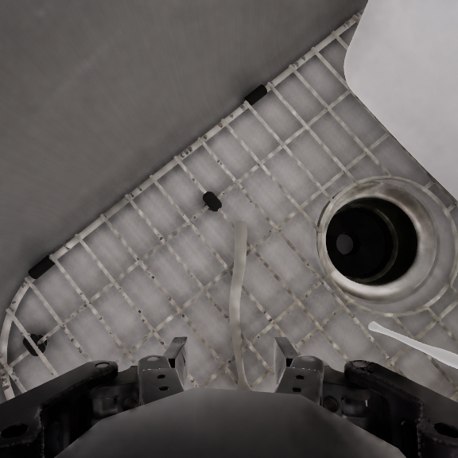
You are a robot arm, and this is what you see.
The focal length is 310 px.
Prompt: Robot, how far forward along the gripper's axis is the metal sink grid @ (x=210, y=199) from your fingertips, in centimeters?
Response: 9.4

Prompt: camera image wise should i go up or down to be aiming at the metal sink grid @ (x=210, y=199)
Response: up

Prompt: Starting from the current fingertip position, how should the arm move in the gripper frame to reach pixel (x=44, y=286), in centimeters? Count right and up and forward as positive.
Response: [-16.5, 2.6, 11.0]

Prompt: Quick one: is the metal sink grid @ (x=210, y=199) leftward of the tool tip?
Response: yes

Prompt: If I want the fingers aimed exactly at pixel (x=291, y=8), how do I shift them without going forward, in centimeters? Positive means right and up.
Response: [4.9, 25.1]

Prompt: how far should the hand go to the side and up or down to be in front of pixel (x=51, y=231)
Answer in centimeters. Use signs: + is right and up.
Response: [-15.0, 7.4]

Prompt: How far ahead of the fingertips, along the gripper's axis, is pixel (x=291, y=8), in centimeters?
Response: 6.3

